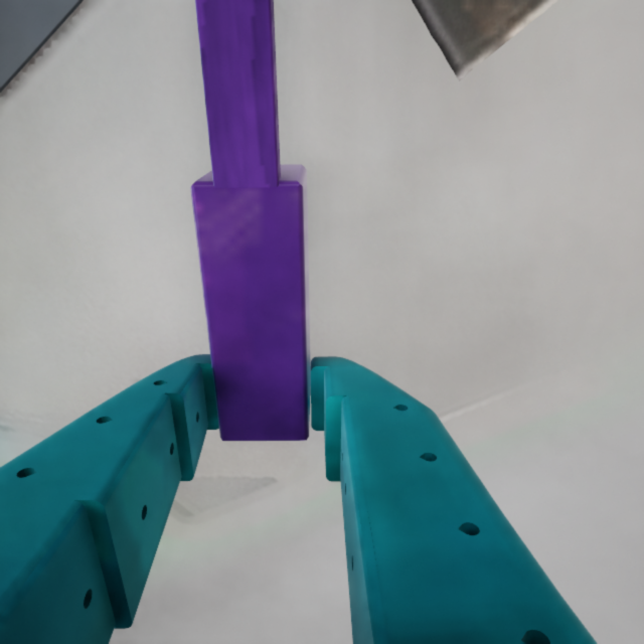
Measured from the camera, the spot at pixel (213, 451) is 14.0 cm away.
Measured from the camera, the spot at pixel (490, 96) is 10.0 cm away.
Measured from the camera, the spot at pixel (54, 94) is 9.9 cm away.
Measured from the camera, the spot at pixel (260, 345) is 6.8 cm away.
